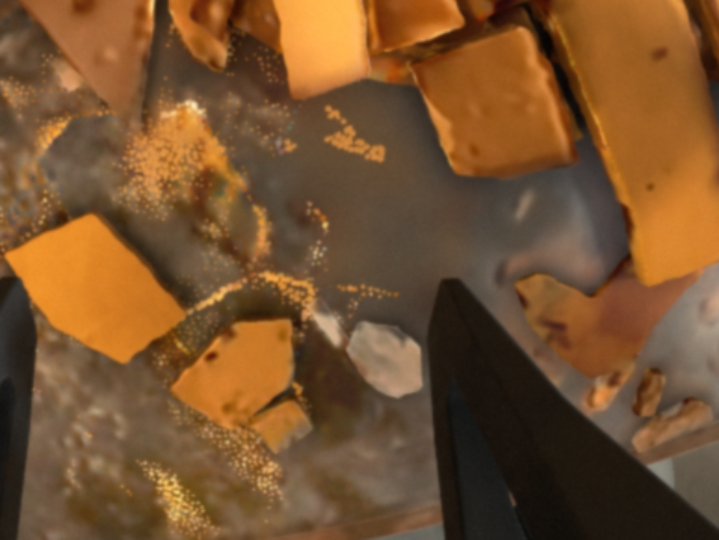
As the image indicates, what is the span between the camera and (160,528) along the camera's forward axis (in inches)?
12.23

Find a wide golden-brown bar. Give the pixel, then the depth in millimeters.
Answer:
(630, 6), 240 millimeters

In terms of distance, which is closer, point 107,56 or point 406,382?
point 107,56

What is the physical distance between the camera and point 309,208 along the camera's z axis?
0.277m

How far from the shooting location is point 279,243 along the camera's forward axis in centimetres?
28.0

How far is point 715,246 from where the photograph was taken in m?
0.282

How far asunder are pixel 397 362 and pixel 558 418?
21.2cm

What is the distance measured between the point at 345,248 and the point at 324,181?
0.083 ft

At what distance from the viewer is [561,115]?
24.0 cm

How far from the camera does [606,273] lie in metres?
0.300

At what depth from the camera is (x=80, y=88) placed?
25.4cm

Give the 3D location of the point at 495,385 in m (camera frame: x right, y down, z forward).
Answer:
(0.016, 0.014, 0.093)

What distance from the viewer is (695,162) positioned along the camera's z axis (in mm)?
266

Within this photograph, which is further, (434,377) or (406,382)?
(406,382)

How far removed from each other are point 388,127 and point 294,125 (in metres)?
0.033

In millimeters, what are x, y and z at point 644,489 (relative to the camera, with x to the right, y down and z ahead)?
(29, 22, 75)

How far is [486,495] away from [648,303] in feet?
0.707
